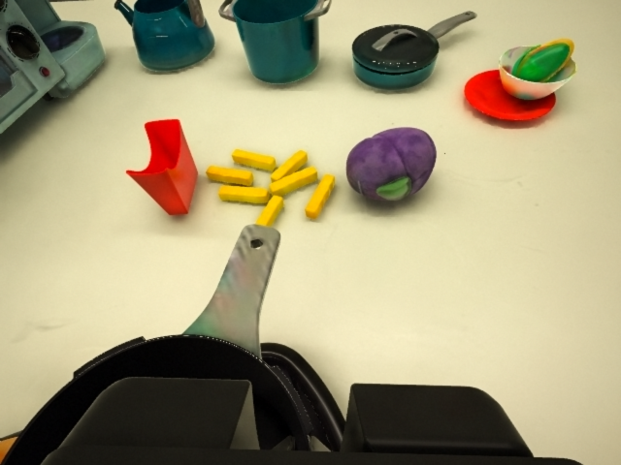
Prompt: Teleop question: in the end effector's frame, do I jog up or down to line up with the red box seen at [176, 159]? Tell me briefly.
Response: Shift up.

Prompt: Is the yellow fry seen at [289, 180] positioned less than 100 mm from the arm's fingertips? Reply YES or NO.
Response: NO

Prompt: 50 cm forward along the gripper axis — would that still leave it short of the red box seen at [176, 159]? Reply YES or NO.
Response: NO

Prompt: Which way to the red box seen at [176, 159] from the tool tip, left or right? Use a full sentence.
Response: The lateral correction needed for the red box seen at [176, 159] is to the left.

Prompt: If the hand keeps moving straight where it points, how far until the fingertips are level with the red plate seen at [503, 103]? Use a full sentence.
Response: The gripper's remaining advance to be level with the red plate seen at [503, 103] is 33 cm.

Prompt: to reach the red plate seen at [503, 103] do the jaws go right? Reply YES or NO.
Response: YES

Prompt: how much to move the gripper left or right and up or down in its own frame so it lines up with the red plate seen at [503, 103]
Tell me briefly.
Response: Move the gripper 23 cm right and 14 cm up.

